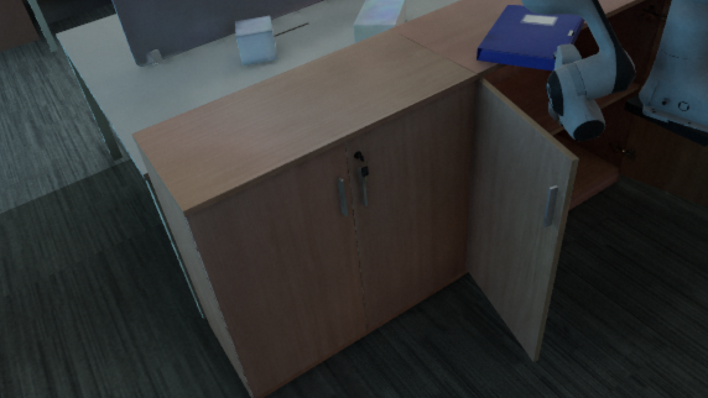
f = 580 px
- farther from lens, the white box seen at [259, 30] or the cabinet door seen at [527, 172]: The white box
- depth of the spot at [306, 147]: 1.46m
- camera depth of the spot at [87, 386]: 2.01m
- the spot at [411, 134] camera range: 1.63m
